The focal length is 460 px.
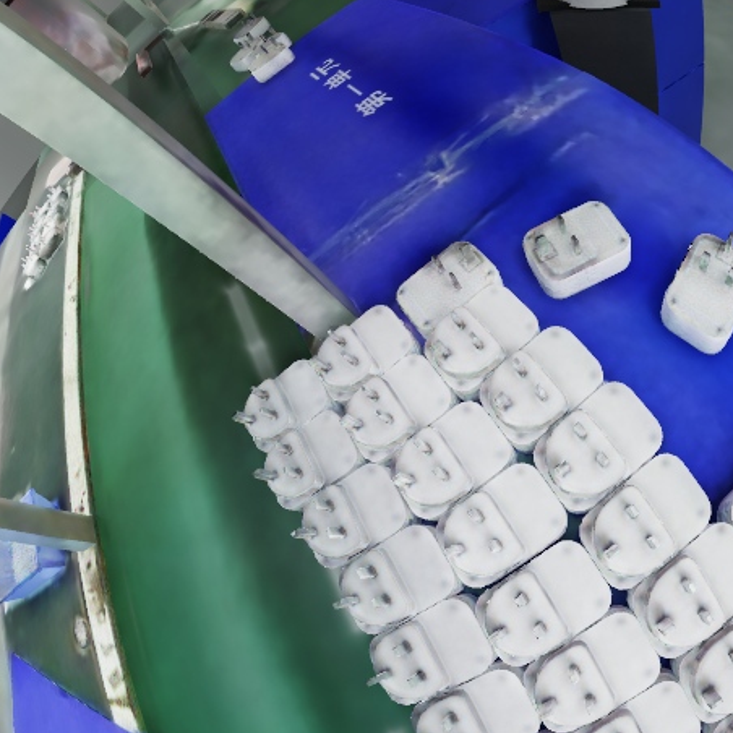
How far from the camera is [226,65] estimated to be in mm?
837

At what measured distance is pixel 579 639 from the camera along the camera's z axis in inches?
8.82

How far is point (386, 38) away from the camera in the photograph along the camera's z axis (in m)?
0.59

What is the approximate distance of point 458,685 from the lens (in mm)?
248

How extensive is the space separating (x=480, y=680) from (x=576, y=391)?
193mm

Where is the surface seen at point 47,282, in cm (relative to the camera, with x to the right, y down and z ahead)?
(-72.5, -20.2, 87.8)

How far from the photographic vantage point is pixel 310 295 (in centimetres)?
34.9

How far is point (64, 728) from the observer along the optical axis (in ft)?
1.32

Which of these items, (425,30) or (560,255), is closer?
(560,255)

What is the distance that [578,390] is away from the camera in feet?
0.92

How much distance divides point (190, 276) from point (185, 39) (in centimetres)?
107.6

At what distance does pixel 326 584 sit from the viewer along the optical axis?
1.172ft

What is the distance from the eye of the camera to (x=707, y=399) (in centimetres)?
26.6

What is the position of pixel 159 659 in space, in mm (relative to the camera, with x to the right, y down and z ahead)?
(-218, 321, 399)

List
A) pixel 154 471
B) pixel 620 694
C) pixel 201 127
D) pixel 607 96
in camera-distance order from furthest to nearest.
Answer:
pixel 201 127, pixel 154 471, pixel 607 96, pixel 620 694

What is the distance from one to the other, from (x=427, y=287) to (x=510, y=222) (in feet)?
0.34

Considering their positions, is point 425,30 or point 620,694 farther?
point 425,30

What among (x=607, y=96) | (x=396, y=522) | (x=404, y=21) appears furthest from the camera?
(x=404, y=21)

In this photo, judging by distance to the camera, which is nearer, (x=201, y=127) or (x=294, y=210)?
(x=294, y=210)

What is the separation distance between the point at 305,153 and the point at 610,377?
1.494ft

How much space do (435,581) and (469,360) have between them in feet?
0.49

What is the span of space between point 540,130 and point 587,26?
0.26 metres

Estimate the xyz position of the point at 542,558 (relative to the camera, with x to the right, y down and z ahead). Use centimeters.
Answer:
(11.0, 11.5, 25.4)
